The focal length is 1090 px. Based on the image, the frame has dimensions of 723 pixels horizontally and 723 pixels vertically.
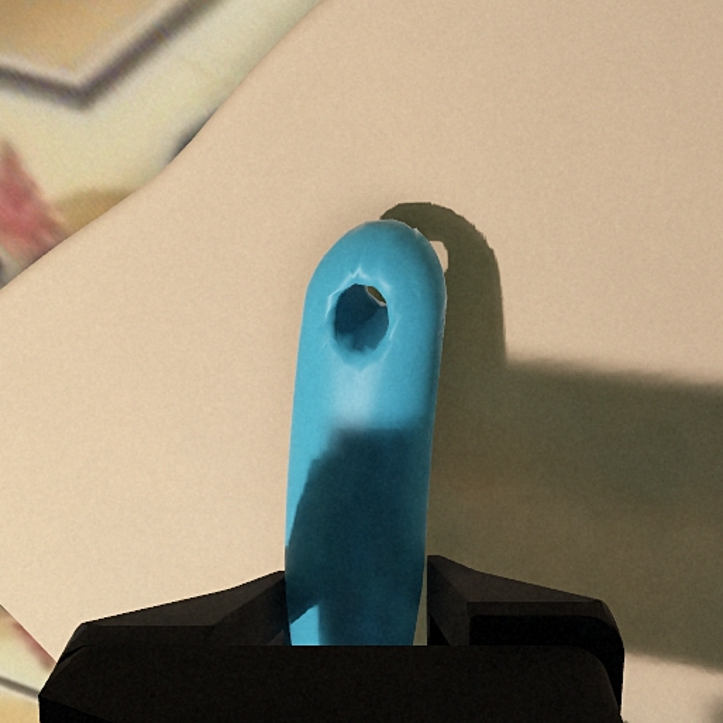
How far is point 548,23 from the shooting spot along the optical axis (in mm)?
173

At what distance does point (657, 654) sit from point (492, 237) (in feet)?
0.351

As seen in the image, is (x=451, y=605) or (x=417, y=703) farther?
(x=451, y=605)

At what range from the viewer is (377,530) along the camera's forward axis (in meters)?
0.190

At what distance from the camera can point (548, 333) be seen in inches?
8.03

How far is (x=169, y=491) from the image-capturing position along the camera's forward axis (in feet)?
0.865

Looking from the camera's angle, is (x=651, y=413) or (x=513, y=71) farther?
(x=651, y=413)

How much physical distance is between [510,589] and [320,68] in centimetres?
9.5

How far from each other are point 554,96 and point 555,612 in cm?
8.6

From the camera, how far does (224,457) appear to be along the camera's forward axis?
251 mm

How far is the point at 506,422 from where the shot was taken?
0.718ft

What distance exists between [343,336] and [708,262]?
6.4cm

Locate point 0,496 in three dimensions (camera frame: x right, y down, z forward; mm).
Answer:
(-94, 35, 286)

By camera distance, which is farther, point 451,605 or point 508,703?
point 451,605

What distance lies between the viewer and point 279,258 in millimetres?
215

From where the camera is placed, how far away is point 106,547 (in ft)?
0.931

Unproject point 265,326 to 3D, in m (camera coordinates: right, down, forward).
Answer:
(-0.020, -0.007, 0.226)

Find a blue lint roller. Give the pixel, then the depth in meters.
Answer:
(367, 454), 0.186 meters
